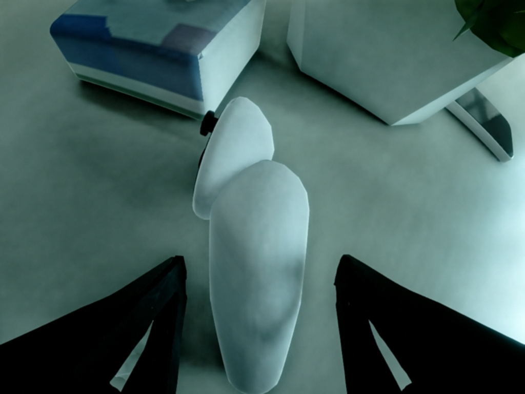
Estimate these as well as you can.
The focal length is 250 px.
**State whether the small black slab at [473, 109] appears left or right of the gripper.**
right

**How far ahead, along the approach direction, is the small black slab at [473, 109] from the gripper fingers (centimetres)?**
approximately 12.5 centimetres

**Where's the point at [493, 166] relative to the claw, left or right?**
right

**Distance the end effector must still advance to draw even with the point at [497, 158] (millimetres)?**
approximately 110 millimetres

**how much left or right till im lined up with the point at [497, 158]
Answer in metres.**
0.250 metres to the right

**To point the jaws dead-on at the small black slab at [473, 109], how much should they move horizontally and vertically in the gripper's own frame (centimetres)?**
20.8 centimetres to the right and 6.2 centimetres up

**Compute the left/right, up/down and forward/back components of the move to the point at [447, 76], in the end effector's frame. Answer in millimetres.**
106 millimetres to the right, 80 millimetres up and 55 millimetres forward

